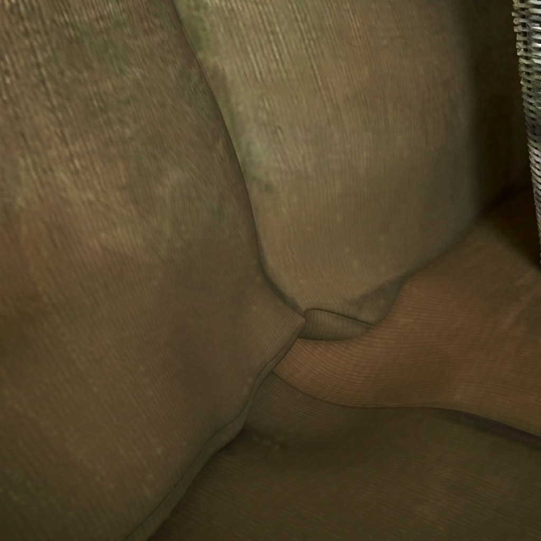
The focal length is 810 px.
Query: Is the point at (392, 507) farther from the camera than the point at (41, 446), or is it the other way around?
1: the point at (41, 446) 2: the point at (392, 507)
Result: 2
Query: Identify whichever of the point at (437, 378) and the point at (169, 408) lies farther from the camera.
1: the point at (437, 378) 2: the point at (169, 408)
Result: 1
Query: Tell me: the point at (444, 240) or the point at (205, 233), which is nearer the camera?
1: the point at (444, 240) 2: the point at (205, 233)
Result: 2
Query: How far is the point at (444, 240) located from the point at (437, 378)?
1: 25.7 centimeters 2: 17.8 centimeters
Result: 2
